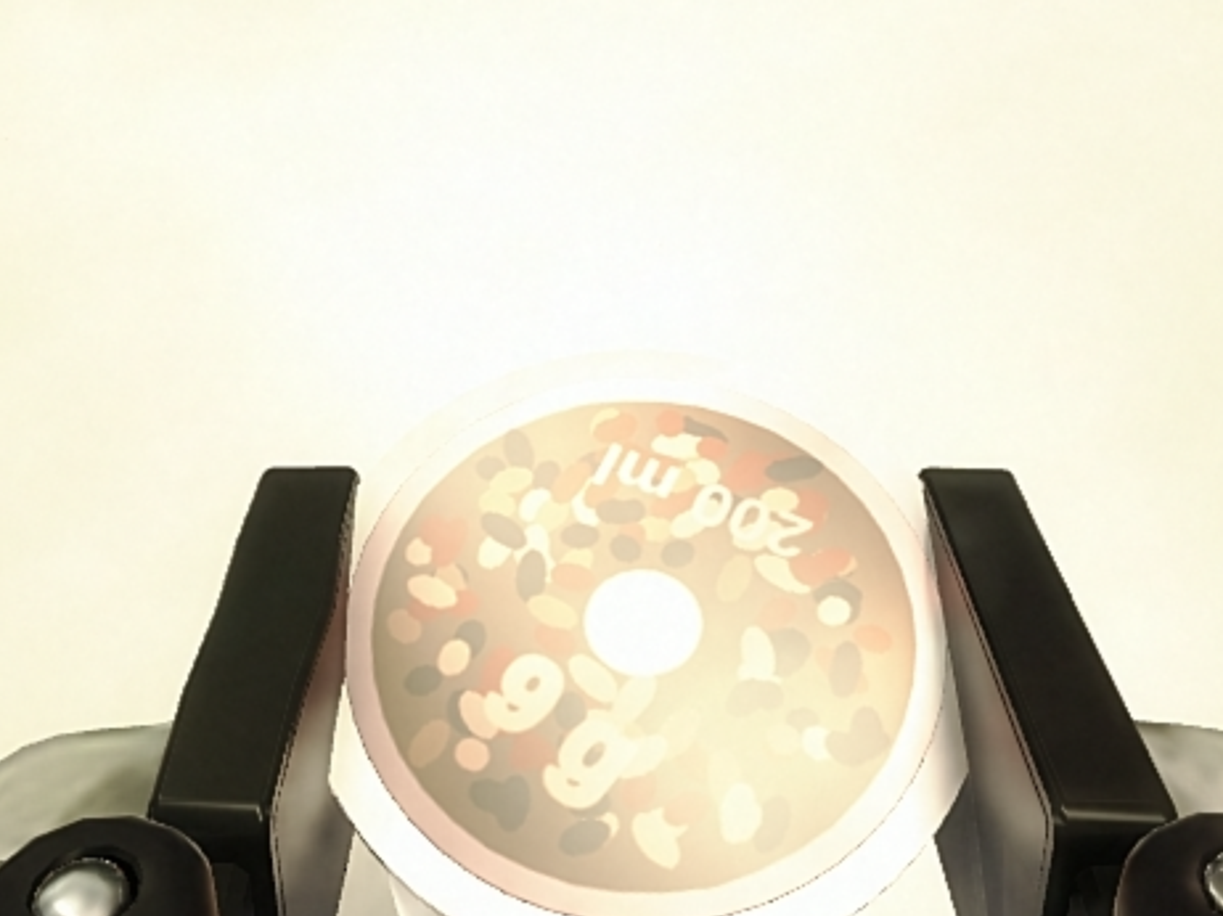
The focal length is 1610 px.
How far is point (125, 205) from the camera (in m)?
0.248
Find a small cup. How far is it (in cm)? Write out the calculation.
Pixel: (565, 546)
Endpoints: (330, 761), (950, 660)
Span in pixels = sqrt((950 - 330)**2 + (761 - 660)**2) = 628 px
Real span ~ 4.1 cm
Distance = focal length * real span / span in pixels = 1610 * 4.1 / 628 = 10.5 cm
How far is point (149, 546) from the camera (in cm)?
21.2
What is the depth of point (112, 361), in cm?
23.1
